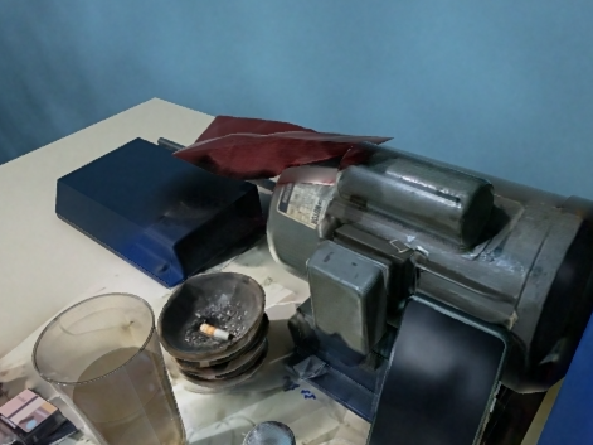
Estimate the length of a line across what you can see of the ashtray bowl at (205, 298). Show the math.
Actual size ≈ 10.0 cm
Opposite edges: (158, 316), (261, 316)
Apparent size = 261 - 158 = 103 px
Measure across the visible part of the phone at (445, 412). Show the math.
Actual size ≈ 8.5 cm
Opposite edges: (380, 392), (485, 425)
Apparent size = √((485 - 380)² + (425 - 392)²) = 110 px
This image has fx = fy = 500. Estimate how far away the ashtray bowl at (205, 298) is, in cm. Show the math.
Depth = focal length · actual size / apparent size = 500 · 10.0 / 103 = 48.5 cm
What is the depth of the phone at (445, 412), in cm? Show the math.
Depth = focal length · actual size / apparent size = 500 · 8.5 / 110 = 38.6 cm
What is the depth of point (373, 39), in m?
0.76
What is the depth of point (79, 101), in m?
1.54
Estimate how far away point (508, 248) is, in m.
0.36
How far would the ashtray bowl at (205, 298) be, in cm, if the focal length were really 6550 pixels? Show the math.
Depth = focal length · actual size / apparent size = 6550 · 10.0 / 103 = 635.9 cm
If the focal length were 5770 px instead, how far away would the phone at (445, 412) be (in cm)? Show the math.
Depth = focal length · actual size / apparent size = 5770 · 8.5 / 110 = 445.9 cm
